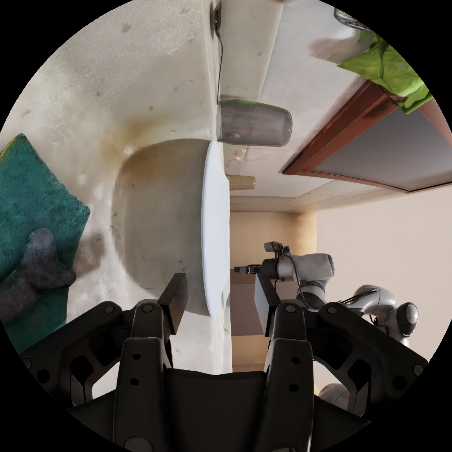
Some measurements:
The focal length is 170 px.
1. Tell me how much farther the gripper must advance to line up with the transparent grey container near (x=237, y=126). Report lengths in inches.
The transparent grey container near (x=237, y=126): 5.4in.
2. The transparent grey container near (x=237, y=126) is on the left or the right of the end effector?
Right, I think.
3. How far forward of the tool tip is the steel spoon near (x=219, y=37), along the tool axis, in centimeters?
About 1.9cm, forward only.
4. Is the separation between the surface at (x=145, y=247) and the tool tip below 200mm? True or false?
true
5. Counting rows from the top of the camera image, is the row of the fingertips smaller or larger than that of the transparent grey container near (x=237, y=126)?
The row number is larger for the fingertips.
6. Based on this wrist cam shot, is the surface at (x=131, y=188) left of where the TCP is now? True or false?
true
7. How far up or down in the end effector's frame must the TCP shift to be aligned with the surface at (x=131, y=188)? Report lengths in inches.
It's 2.8in up.
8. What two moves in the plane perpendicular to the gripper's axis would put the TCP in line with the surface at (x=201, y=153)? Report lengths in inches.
It's 1.1in to the left and 4.5in up.
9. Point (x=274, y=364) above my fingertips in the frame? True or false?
False.
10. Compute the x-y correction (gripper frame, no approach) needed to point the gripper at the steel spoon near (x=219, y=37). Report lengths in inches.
It's 0.1in to the left and 8.8in up.
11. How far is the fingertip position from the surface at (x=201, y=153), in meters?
0.163m in a straight line.
